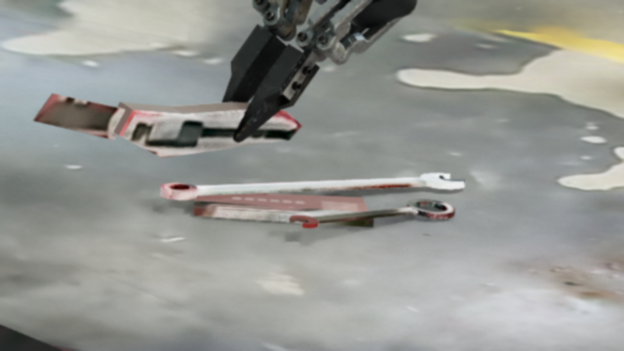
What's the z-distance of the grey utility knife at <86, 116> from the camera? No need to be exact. 1.2 meters, roughly.
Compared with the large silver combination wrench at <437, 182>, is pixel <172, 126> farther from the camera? no
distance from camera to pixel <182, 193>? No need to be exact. About 1.5 meters from the camera.
